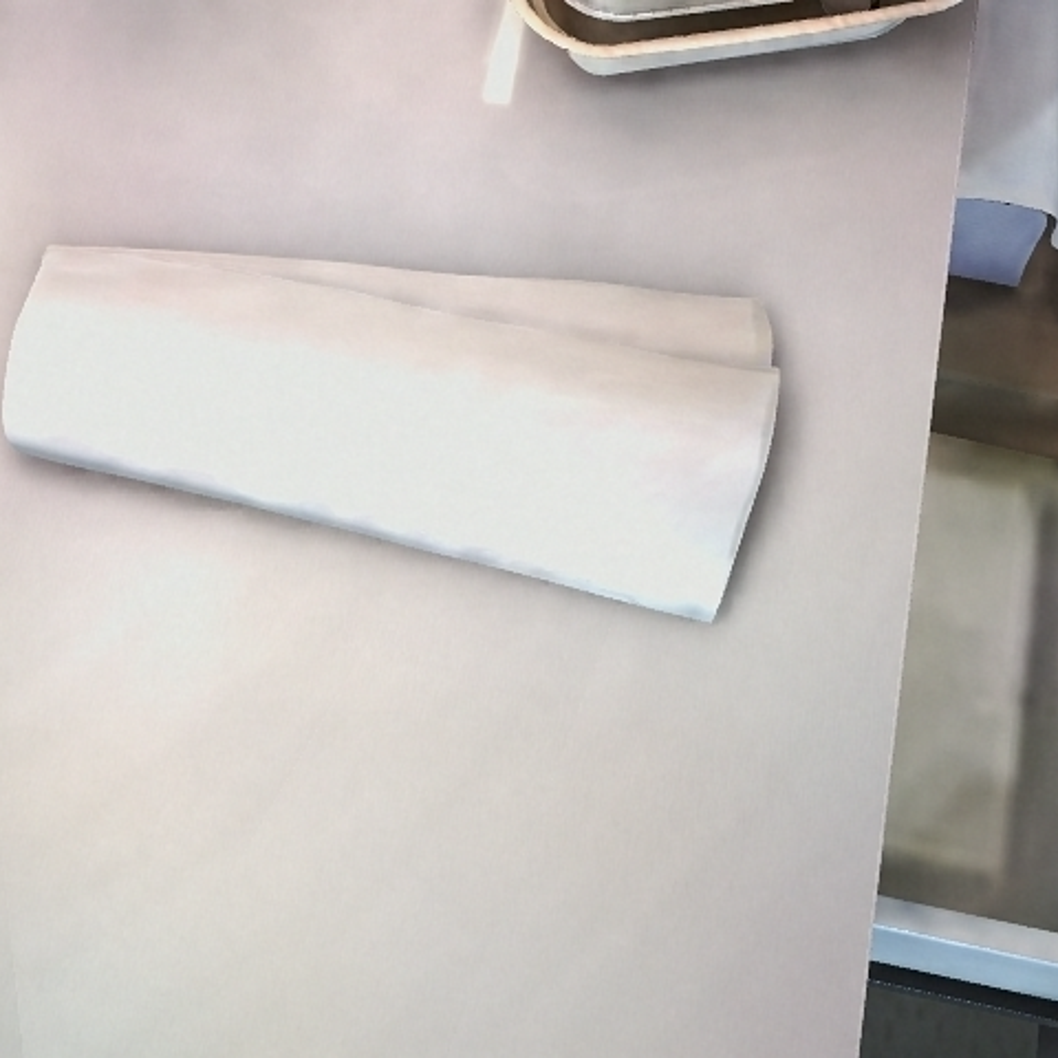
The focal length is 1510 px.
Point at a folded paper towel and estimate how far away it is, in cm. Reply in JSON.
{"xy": [369, 378], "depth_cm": 46.9}
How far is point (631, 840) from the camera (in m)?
0.45
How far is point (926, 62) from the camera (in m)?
0.52
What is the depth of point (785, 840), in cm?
44.4
